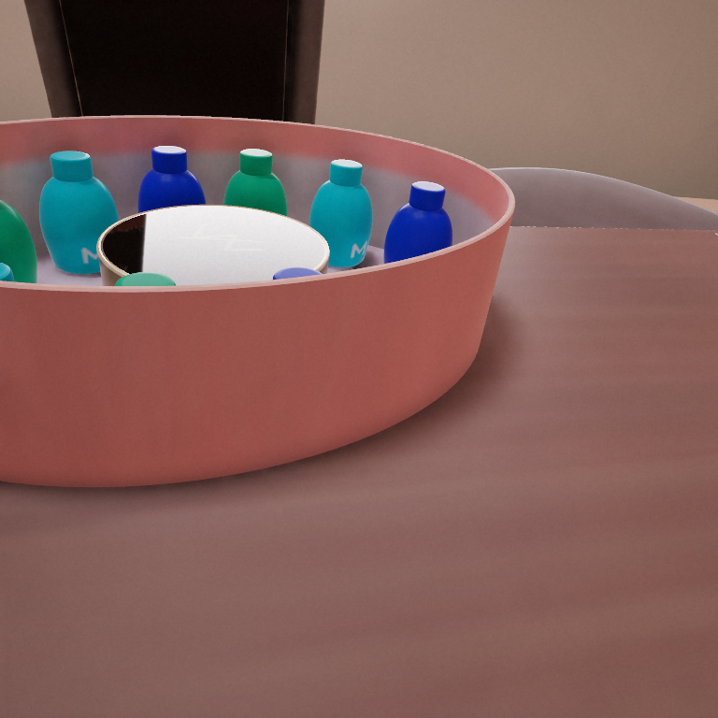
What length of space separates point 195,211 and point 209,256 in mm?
41

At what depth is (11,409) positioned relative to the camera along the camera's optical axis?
0.406 ft

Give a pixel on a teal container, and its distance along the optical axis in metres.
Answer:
[86,204], 0.208 metres

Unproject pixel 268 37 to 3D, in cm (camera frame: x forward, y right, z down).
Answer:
(42.2, -6.5, -23.1)

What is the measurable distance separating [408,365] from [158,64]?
38.0 cm

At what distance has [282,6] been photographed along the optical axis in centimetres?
41.0

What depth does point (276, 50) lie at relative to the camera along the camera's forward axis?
1.406 feet

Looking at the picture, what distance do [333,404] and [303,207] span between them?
150 millimetres

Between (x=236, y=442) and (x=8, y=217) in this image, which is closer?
(x=236, y=442)

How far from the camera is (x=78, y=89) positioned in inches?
17.14

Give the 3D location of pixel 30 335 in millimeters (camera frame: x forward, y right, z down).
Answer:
(114, -64, -5)

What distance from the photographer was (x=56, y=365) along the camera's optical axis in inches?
4.65

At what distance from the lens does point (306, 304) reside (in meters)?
0.127

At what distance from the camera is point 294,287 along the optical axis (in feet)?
0.405

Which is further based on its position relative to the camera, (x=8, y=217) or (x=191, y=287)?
(x=8, y=217)

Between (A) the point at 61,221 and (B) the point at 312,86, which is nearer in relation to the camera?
(A) the point at 61,221

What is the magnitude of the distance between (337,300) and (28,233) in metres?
0.123

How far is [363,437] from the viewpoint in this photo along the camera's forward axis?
0.531 feet
